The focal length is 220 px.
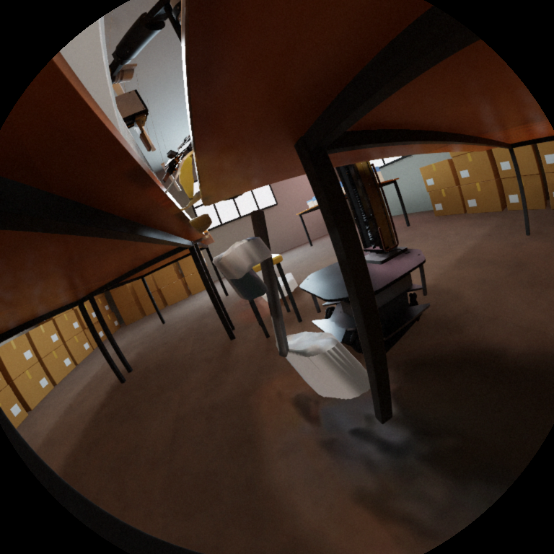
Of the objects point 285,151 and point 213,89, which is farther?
point 285,151

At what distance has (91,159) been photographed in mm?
138

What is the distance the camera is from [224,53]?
9.5cm

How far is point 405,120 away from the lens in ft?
1.076

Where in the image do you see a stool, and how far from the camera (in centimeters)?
(276,257), 124.6 centimeters

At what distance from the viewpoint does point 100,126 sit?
0.106m

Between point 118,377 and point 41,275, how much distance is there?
144.1 centimetres

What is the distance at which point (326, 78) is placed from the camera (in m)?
0.160

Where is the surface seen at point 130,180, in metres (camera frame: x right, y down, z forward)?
(-0.202, -0.133, 0.231)

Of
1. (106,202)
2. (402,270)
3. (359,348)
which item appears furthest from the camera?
(359,348)

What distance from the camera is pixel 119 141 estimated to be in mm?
142

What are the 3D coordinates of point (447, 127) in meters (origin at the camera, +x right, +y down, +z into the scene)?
(0.507, -0.445, 0.387)

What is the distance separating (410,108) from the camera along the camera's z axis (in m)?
0.263

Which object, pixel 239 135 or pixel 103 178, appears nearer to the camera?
pixel 103 178

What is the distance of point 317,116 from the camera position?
0.258 metres

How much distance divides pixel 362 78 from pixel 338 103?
0.057 metres

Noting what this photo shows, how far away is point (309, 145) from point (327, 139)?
43 millimetres

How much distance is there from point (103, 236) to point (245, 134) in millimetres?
282
